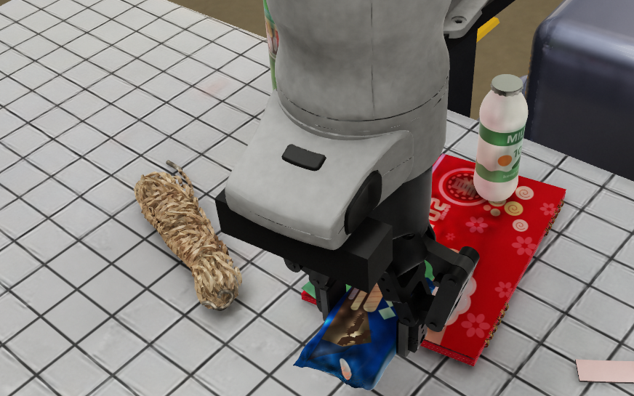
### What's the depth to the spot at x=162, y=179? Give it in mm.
773

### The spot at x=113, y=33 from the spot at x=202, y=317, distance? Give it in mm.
466

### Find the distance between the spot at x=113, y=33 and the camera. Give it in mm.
1016

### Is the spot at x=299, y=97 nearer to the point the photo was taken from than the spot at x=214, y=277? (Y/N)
Y

